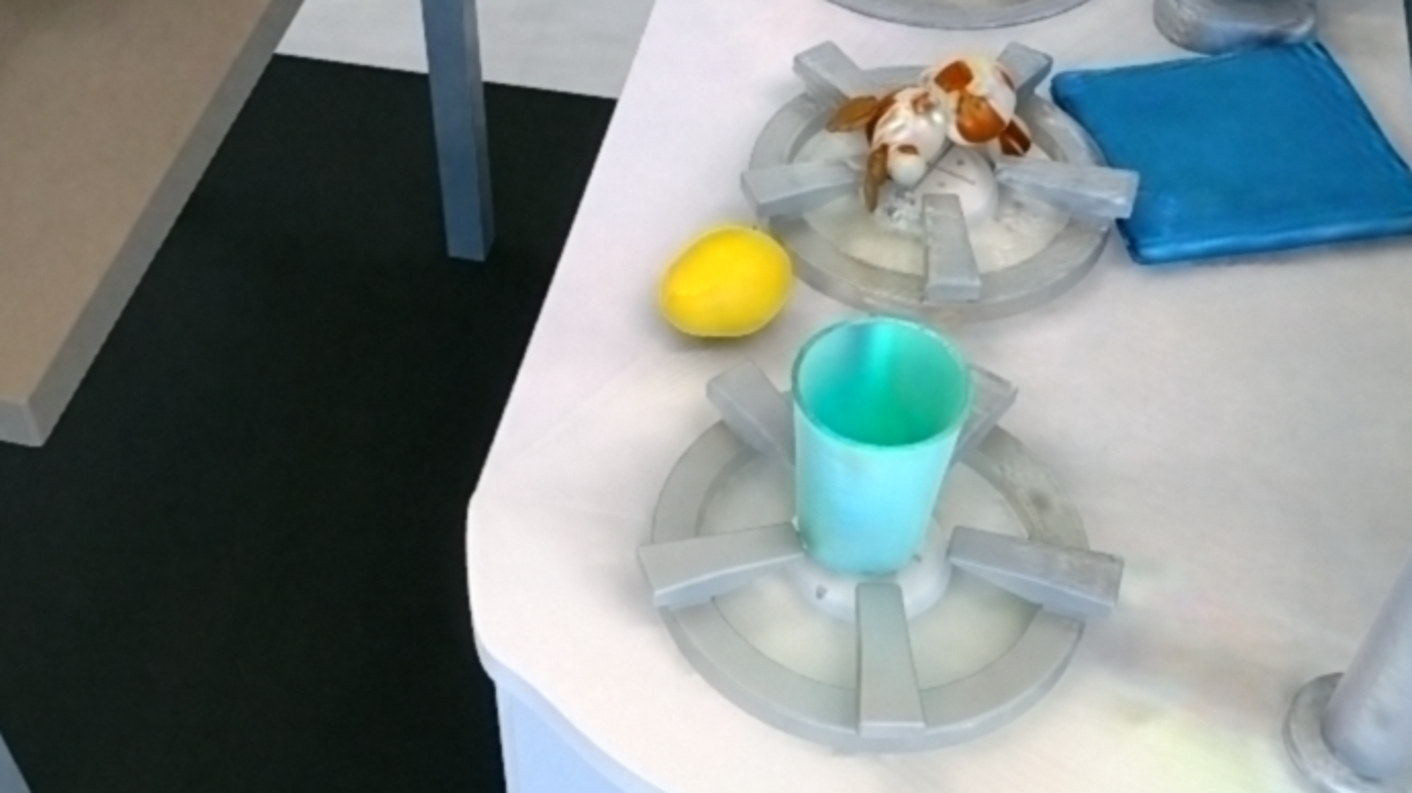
[request] Check whether the width of the green cup at (888, 374) is under 0.06 m.
[reply] Yes.
[request] What's the span of the green cup at (888, 374) along its longest direction (m)? Digits only.
[reply] 0.075
[request] Which one is less deep in the scene, the green cup at (888, 374) or the blue cloth at (1259, 170)?
[reply] green cup
